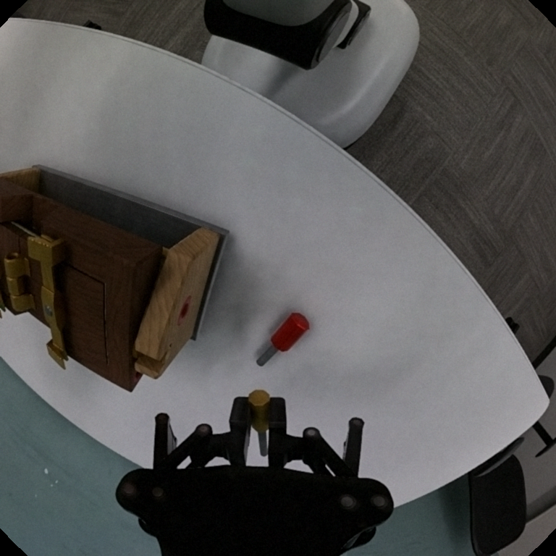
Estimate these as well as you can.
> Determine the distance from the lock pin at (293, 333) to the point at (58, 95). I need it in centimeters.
28.0 cm
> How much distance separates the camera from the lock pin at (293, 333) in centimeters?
17.3 cm
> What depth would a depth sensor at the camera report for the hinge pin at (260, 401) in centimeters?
11.0 cm
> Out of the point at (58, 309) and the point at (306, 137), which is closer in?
The point at (58, 309)
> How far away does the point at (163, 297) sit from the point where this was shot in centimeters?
11.0 cm
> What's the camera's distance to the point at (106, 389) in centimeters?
25.8 cm
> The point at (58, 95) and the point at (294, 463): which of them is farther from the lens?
The point at (294, 463)
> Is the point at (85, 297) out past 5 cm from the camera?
Yes
